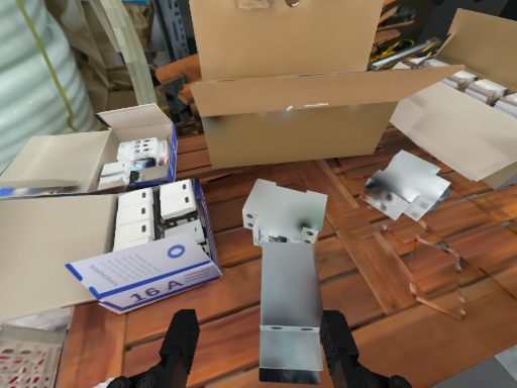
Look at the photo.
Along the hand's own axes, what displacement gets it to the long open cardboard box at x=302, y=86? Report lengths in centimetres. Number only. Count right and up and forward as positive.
[4.4, 9.5, 17.7]
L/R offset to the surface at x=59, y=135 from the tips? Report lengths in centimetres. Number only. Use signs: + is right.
-30.9
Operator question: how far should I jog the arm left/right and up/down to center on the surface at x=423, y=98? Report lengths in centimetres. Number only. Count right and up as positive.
[27.6, 7.5]
